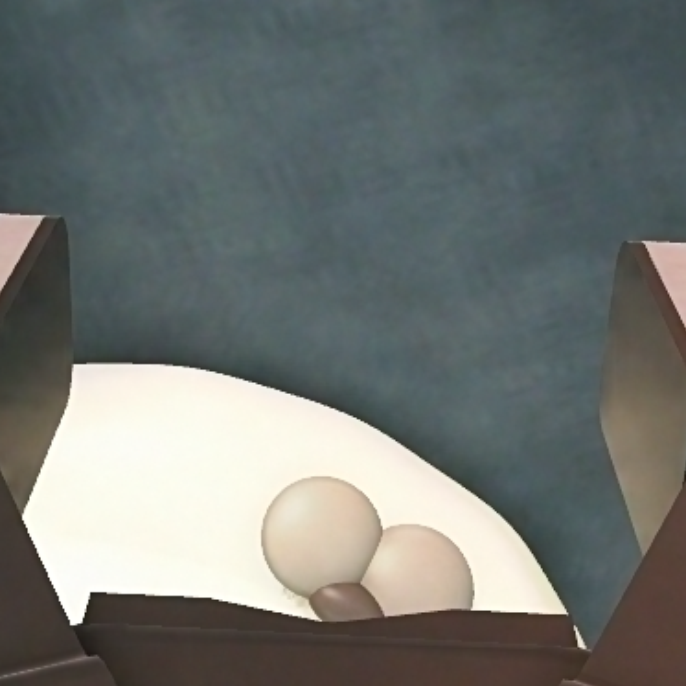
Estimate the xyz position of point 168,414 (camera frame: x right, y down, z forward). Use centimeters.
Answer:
(-3.1, 1.3, 25.9)

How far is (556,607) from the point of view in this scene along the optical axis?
11.24 inches

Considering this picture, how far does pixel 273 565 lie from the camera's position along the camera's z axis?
252mm

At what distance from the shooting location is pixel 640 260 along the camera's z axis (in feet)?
0.482

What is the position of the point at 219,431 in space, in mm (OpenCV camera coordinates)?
(-22, 16, 258)

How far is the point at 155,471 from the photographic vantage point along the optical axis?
0.254 metres

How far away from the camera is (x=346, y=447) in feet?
0.872

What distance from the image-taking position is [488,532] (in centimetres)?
27.6

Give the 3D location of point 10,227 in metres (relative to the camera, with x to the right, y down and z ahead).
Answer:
(-0.034, -0.012, 0.148)

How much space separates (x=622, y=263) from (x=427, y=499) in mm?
122

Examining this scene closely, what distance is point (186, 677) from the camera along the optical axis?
0.280 ft

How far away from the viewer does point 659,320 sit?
0.136 meters

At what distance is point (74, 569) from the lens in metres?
0.251

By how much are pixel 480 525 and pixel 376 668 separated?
0.190 m
